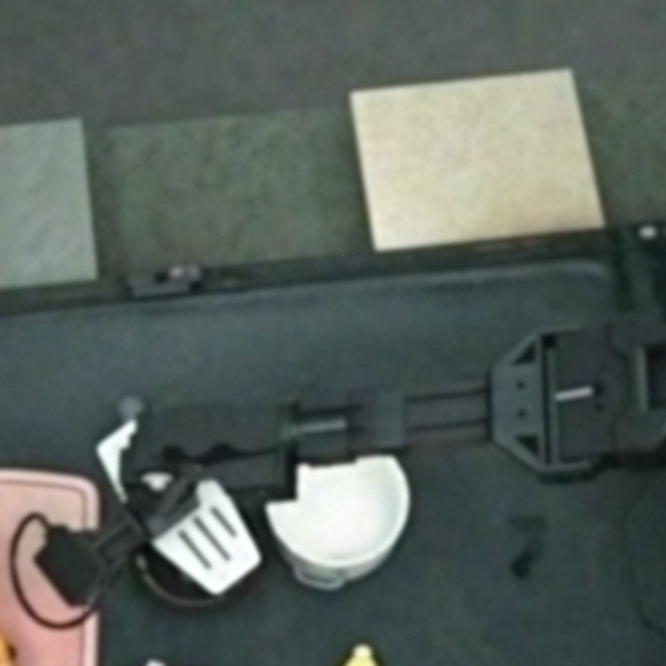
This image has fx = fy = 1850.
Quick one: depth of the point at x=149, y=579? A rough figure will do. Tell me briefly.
The point at x=149, y=579 sits about 147 centimetres away.
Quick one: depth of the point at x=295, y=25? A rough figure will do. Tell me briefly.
The point at x=295, y=25 sits about 263 centimetres away.
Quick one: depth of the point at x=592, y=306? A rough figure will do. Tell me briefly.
The point at x=592, y=306 sits about 162 centimetres away.
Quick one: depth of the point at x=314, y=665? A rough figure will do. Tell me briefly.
The point at x=314, y=665 sits about 148 centimetres away.
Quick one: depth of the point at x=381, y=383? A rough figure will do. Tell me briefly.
The point at x=381, y=383 sits about 158 centimetres away.
